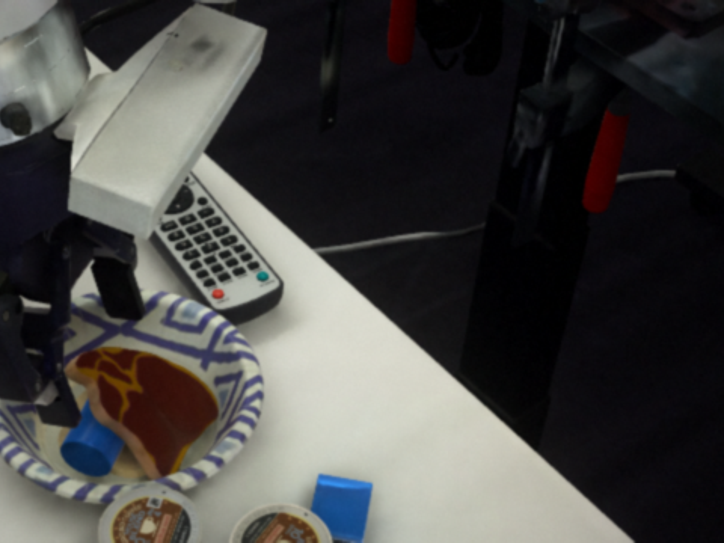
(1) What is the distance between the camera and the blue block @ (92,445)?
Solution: 708mm.
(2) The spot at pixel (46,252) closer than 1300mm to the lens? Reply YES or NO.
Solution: YES.
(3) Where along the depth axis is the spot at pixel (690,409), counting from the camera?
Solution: 1791mm.
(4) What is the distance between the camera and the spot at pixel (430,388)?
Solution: 799mm.
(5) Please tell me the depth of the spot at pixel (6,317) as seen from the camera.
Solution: 607mm.
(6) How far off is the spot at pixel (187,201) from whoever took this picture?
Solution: 867mm.
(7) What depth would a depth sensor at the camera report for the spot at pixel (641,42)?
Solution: 809mm.
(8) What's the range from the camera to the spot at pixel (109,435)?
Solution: 716mm.
